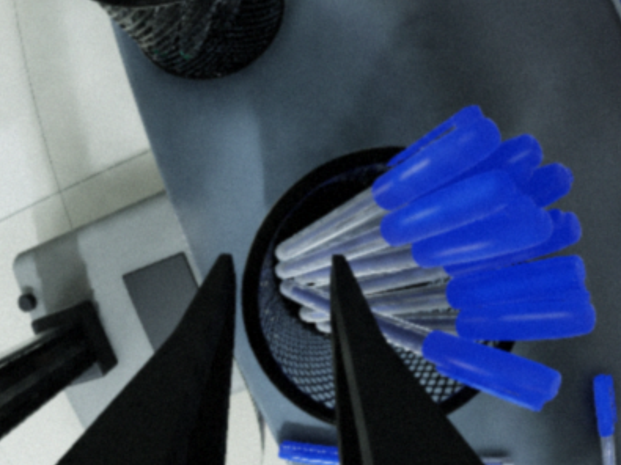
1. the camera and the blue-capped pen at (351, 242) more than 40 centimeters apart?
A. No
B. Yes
A
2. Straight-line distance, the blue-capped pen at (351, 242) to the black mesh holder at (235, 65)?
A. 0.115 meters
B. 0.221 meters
A
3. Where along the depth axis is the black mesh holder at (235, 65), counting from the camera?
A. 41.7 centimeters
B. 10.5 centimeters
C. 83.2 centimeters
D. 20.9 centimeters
D
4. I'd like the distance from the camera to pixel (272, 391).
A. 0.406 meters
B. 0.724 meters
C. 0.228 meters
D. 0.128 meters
C
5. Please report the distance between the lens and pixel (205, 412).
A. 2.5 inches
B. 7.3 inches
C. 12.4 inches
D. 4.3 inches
D
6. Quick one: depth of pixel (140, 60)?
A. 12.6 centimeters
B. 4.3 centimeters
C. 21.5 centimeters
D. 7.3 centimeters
C
